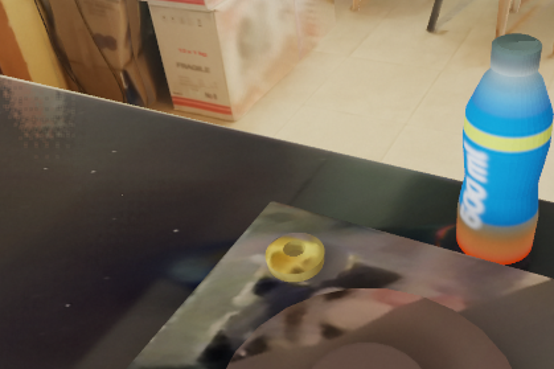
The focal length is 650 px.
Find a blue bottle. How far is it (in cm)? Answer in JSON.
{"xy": [512, 156], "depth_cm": 47.9}
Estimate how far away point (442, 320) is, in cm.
39.4
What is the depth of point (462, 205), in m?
0.54
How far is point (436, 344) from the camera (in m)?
0.38
